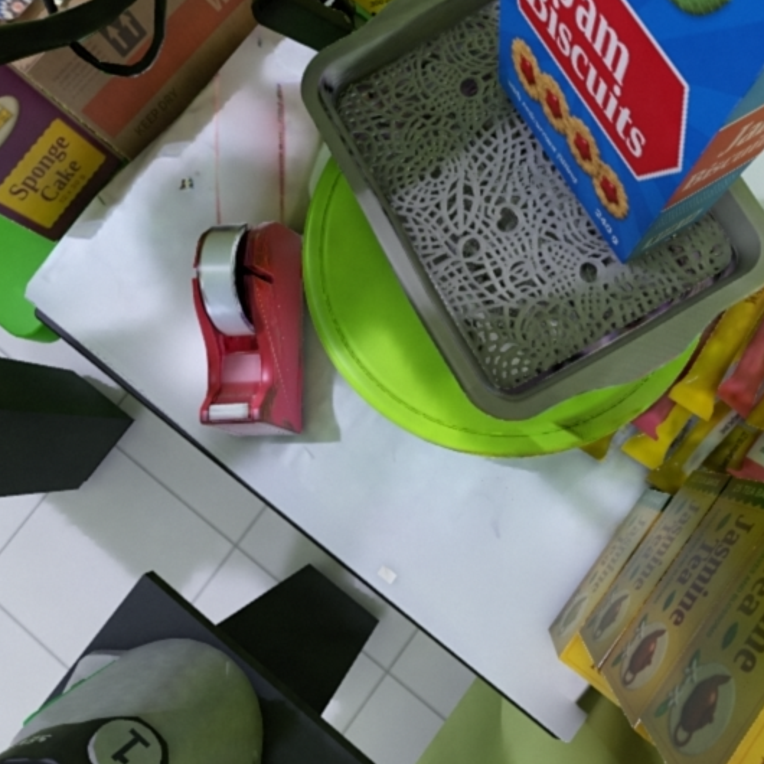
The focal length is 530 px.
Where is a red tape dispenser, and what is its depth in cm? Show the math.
Position in the image: (251, 297)
Opposite edges: (246, 223), (251, 435)
Size in the image = √((251 − 246)² + (435 − 223)²) = 212 px
Actual size ≈ 16.4 cm
Distance from the camera = focal length × actual size / size in the image = 530 × 16.4 / 212 = 41.0 cm
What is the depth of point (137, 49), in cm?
45.3
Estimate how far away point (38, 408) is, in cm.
67.0
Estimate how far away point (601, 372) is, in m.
0.276
